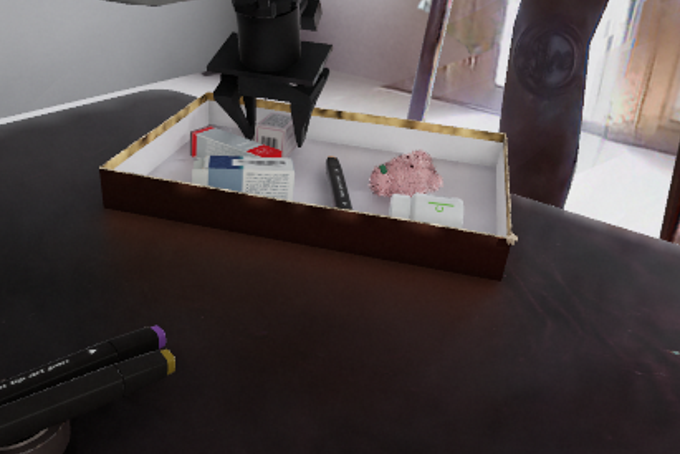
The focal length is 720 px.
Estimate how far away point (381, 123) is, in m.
0.753
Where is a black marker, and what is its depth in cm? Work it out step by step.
Location: (20, 425)
Opposite edges: (22, 397), (35, 432)
Apparent size = √((35 − 22)² + (432 − 397)²) = 37 px
Physical size ≈ 1.6 cm
Distance = focal length × physical size ÷ apparent size = 720 × 1.6 ÷ 37 = 31.1 cm
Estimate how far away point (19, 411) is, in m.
0.323
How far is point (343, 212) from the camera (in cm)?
53.3
